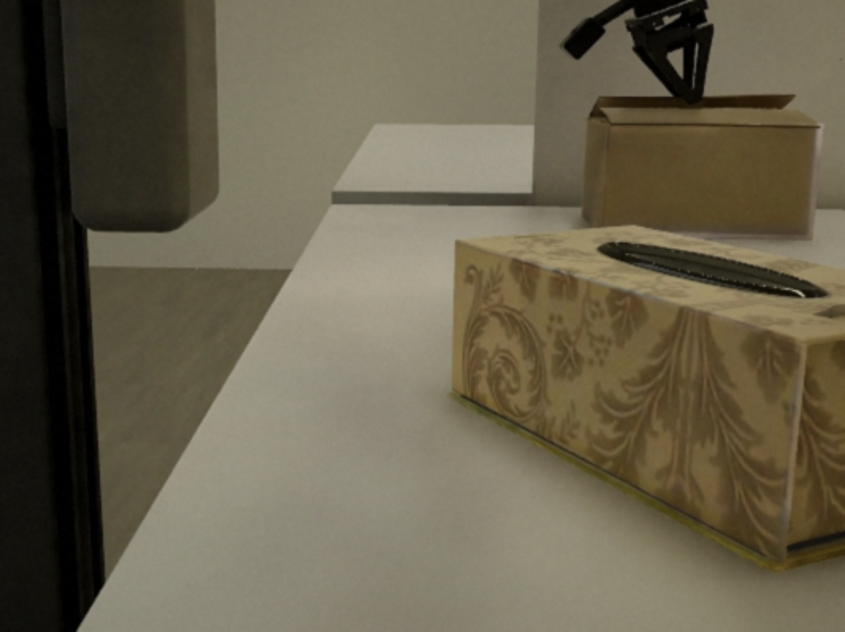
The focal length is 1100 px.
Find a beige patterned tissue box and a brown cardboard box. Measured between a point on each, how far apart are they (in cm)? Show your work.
Beige patterned tissue box: pixel (604, 357), depth ≈ 47.3 cm
Brown cardboard box: pixel (665, 186), depth ≈ 110.1 cm
Gap across the image ≈ 26.0 cm
Depth gap = 110.1 − 47.3 = 62.8 cm
Total distance = √(gap across the image² + depth gap²) = √(26.0² + 62.8²) = 68.0 cm
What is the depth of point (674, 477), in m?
0.44
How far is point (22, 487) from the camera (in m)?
0.93
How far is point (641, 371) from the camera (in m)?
0.45
